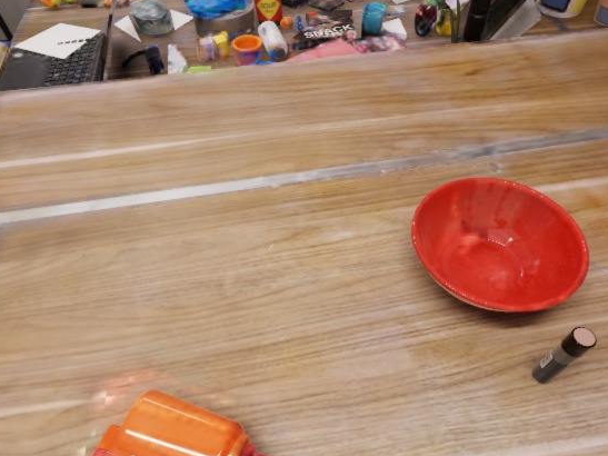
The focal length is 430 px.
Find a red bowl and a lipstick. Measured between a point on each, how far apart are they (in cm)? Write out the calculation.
Red bowl: pixel (507, 257), depth ≈ 45.7 cm
Lipstick: pixel (576, 345), depth ≈ 32.2 cm
Gap in the image plane ≈ 7.4 cm
Depth gap = 45.7 - 32.2 = 13.5 cm
Total distance = √(gap in the image plane² + depth gap²) = √(7.4² + 13.5²) = 15.4 cm
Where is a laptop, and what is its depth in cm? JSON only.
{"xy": [23, 75], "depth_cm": 86.9}
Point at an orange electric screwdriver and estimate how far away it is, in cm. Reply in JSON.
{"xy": [148, 437], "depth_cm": 31.6}
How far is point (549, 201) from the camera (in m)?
0.43
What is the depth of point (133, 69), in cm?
90.4
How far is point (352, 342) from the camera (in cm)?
40.8
